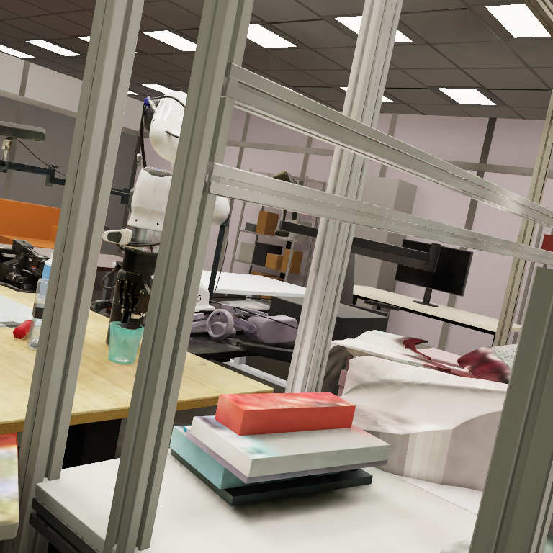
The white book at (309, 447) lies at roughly 93 cm from the camera.
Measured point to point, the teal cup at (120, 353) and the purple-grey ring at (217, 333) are 60 cm apart.
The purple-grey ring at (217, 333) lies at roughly 193 cm from the camera.
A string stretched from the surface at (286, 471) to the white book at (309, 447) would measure 6 cm.
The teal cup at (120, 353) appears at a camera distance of 136 cm.
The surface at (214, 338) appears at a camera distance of 190 cm.
